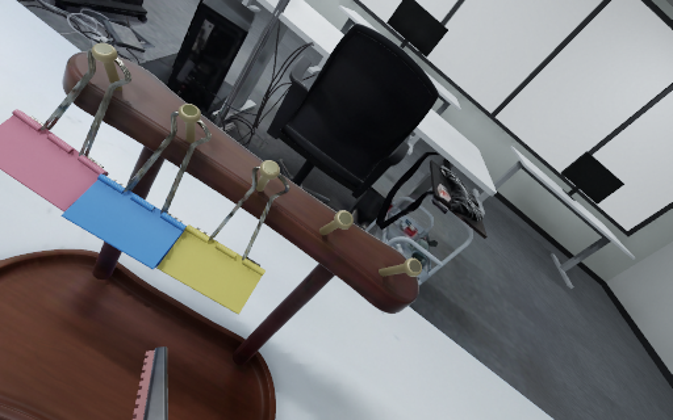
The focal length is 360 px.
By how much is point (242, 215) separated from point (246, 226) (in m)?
0.02

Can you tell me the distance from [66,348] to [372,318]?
33.2cm

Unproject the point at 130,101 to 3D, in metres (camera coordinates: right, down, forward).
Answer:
(-0.110, -0.058, 0.190)

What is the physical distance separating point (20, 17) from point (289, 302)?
1.769 ft

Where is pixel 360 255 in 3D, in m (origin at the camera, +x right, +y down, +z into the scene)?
(0.015, 0.028, 0.222)

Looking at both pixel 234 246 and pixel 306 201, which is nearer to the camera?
pixel 306 201

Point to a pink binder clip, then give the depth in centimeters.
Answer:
(33, 138), 18.1 centimeters

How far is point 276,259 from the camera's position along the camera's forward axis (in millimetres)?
442

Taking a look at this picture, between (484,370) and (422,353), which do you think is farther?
(484,370)

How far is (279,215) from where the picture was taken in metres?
0.21

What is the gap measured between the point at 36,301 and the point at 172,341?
9.9cm

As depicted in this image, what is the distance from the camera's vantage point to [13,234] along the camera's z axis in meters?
0.28

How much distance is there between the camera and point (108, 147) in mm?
403

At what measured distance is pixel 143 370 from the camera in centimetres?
13.0

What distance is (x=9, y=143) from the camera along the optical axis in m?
0.18

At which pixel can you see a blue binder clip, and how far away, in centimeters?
(126, 213), 18.7 centimeters

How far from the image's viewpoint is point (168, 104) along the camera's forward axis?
210 mm

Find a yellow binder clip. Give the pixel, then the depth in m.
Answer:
[220, 282], 0.197 m

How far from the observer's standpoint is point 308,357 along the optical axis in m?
0.37

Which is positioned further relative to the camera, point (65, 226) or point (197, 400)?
point (65, 226)
